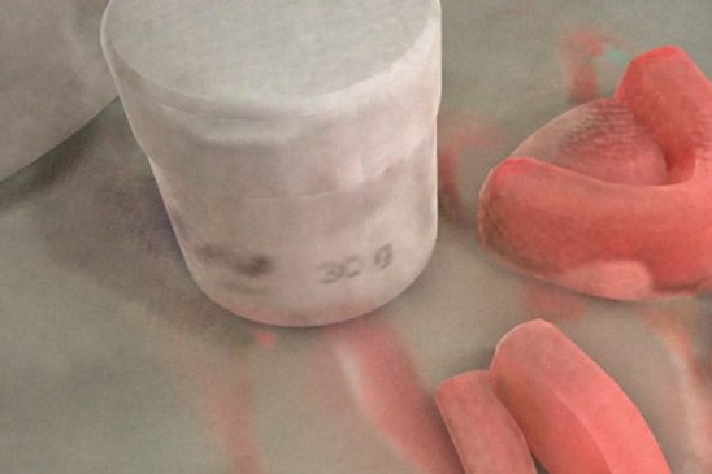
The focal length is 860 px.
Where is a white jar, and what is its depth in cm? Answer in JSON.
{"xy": [256, 249], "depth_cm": 13.3}
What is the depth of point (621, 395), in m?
0.126
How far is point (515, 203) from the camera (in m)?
0.150
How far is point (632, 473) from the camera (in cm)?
11.8
